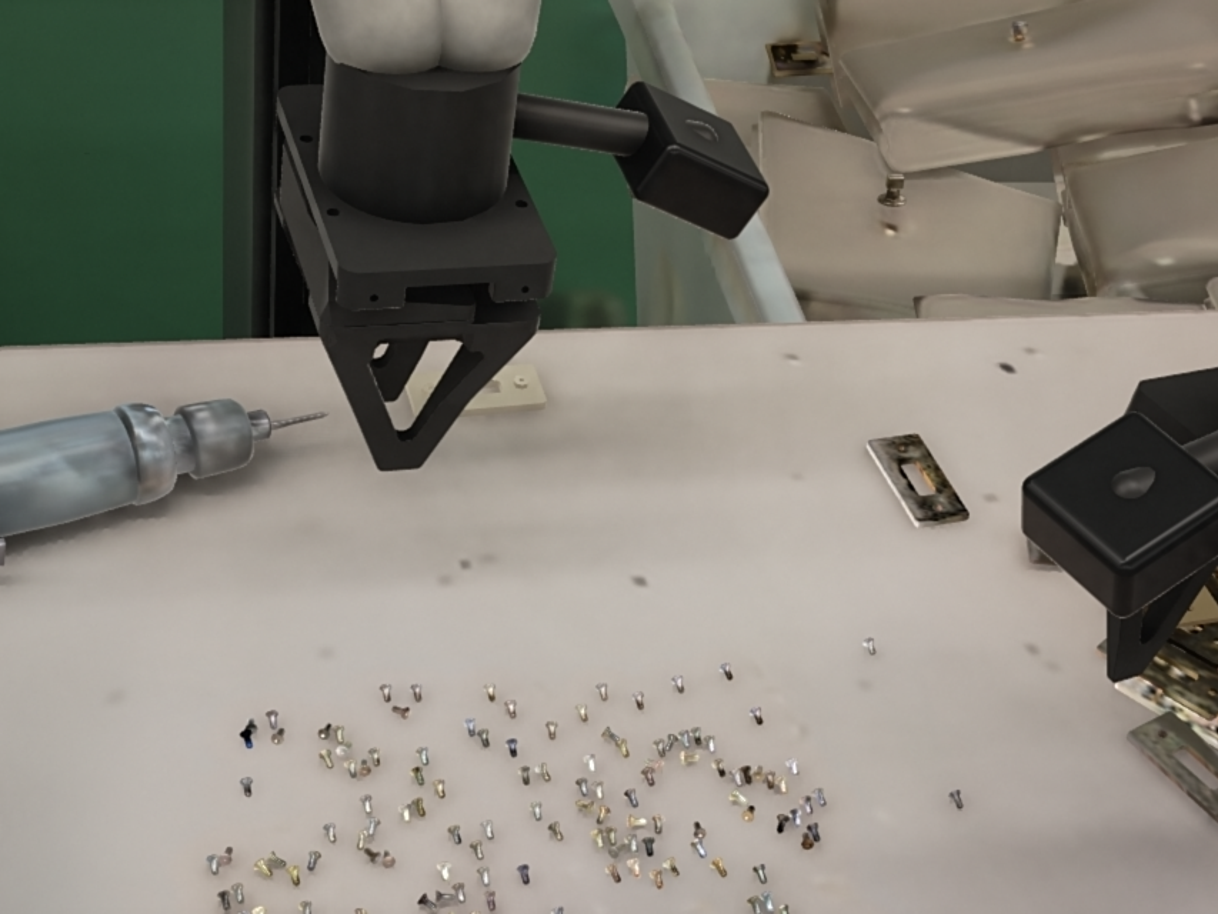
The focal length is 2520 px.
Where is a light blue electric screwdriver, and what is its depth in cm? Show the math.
Pixel: (83, 483)
Opposite edges: (149, 405), (168, 492)
Apparent size = √((168 - 149)² + (492 - 405)²) = 89 px
Real size ≈ 2.9 cm
Distance = focal length × real size / apparent size = 2520 × 2.9 / 89 = 82.1 cm
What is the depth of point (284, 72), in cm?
129.1
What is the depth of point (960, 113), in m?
1.668
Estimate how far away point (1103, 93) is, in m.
1.690
